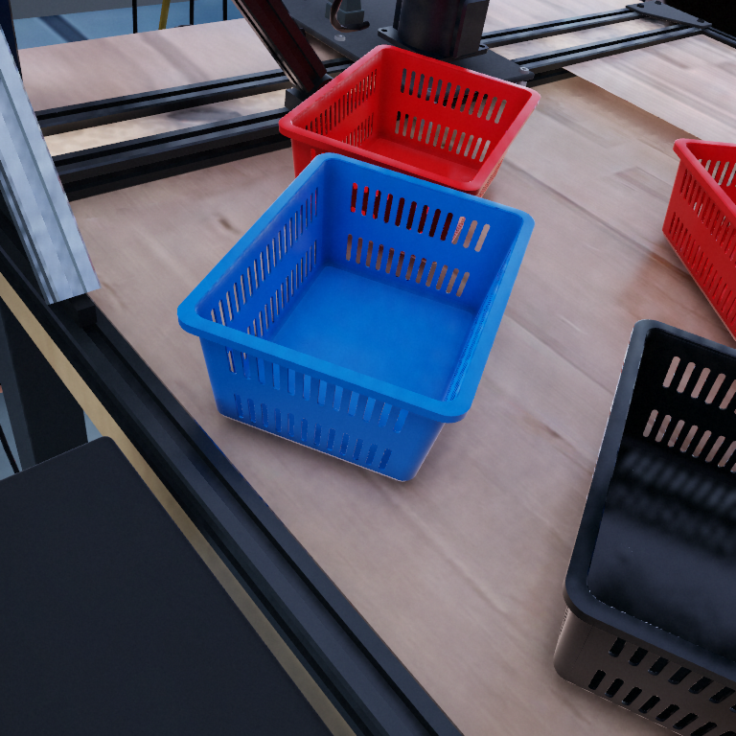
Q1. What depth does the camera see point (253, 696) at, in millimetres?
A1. 236 millimeters.

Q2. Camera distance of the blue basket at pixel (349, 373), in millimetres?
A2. 275 millimeters.

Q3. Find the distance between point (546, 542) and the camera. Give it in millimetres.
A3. 311 millimeters.

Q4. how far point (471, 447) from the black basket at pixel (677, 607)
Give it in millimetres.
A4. 105 millimeters.

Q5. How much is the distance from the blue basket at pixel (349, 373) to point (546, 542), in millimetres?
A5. 112 millimeters.

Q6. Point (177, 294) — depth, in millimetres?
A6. 390 millimeters.

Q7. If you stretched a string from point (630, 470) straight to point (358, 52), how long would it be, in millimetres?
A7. 409 millimeters.

